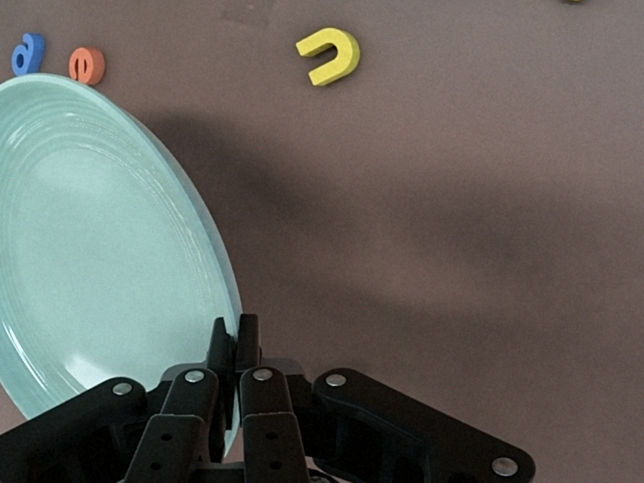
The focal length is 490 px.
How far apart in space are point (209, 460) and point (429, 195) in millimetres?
158

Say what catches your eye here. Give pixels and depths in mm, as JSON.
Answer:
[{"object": "orange round letter", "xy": [94, 63], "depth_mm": 269}]

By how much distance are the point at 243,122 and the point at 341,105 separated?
0.183ft

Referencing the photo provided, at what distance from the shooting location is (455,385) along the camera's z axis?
0.799ft

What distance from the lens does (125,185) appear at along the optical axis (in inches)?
7.25

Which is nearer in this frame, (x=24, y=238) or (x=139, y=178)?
(x=139, y=178)

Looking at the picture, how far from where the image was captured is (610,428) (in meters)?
0.21

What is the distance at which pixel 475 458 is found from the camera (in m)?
0.09

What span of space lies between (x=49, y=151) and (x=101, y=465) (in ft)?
0.49

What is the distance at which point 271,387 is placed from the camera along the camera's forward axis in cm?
11.7

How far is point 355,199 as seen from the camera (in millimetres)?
238

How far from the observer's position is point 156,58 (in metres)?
0.26

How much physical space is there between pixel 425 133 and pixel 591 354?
0.13m

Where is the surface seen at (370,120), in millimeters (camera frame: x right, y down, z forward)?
(23, -56, 224)

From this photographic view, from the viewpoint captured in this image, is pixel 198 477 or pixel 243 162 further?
pixel 243 162

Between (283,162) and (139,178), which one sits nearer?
(139,178)

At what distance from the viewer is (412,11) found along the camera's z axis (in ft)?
0.66

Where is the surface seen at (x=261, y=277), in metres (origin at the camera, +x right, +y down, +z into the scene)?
(-0.034, 0.020, 0.274)
